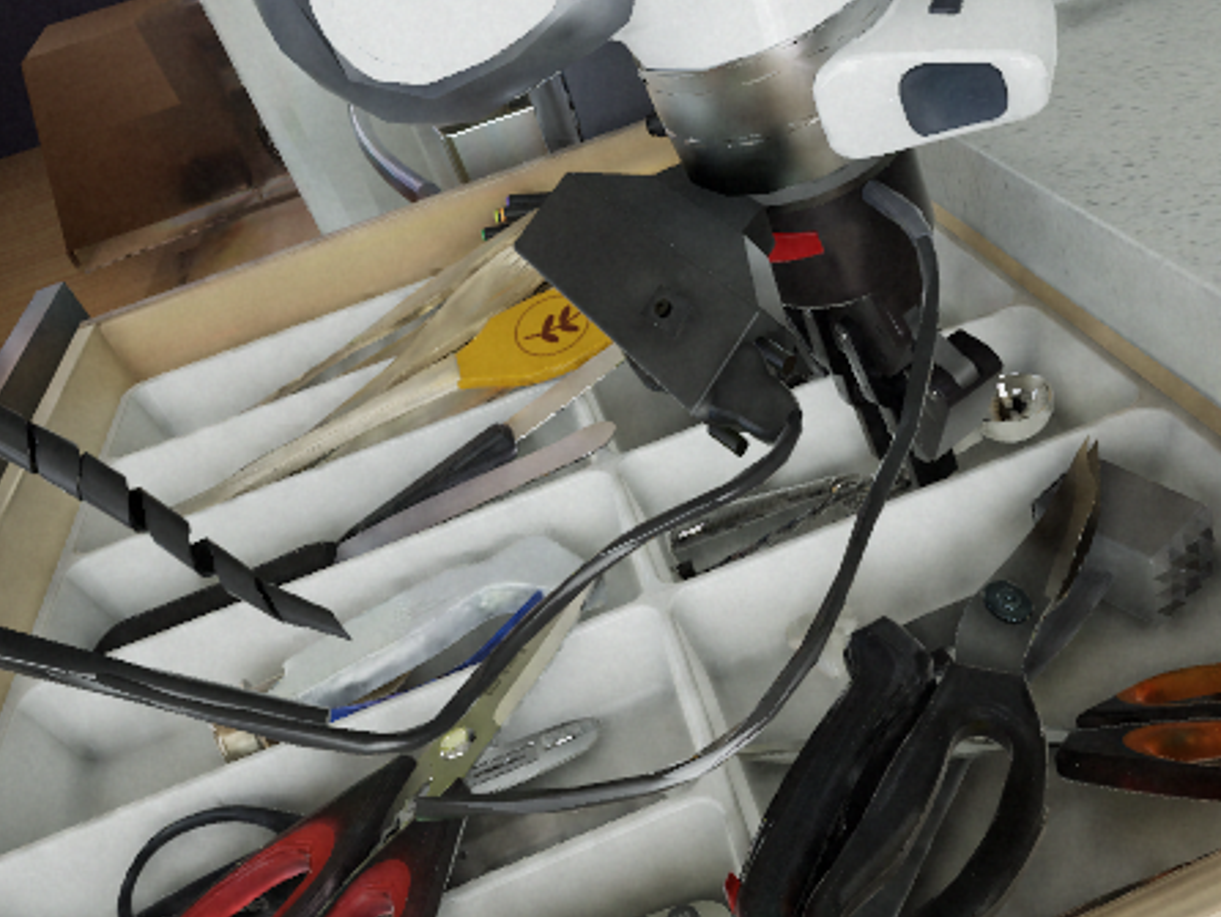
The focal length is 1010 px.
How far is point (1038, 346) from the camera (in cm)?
50.0
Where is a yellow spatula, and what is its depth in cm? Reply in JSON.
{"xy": [537, 335], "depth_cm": 56.1}
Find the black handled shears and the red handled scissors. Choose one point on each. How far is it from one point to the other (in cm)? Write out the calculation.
Black handled shears: pixel (877, 789), depth ≈ 29.9 cm
Red handled scissors: pixel (332, 901), depth ≈ 30.9 cm
Difference across the image ≈ 16.9 cm
Depth difference = 30.9 - 29.9 = 1.0 cm
Straight-line distance = sqrt(difference across the image^2 + depth difference^2) = sqrt(16.9^2 + 1.0^2) = 16.9 cm
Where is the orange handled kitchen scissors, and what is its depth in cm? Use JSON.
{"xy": [1164, 748], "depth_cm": 30.9}
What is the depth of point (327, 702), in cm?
41.1
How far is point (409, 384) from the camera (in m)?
0.56
